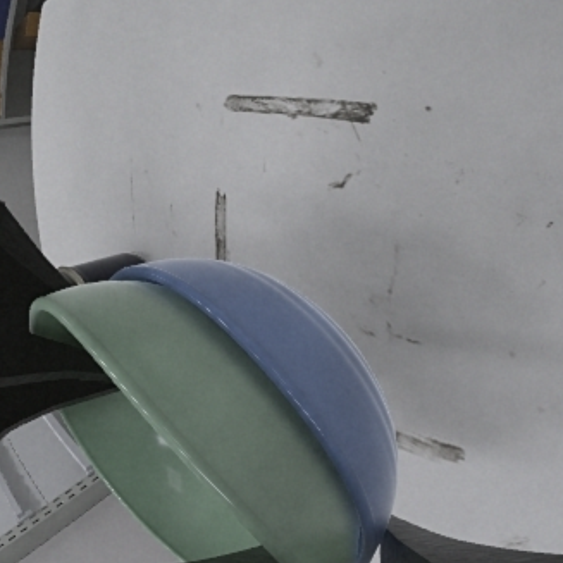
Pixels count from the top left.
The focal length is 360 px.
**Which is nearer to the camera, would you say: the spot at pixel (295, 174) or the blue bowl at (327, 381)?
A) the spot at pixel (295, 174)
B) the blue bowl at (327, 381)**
B)

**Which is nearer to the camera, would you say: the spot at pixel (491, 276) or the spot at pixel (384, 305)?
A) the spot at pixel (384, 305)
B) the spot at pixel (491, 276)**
B)

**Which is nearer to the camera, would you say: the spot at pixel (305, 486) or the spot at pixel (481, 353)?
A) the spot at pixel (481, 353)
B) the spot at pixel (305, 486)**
B)

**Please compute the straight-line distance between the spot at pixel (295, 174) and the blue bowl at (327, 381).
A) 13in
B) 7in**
B)

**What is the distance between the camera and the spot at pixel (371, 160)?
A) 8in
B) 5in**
A)

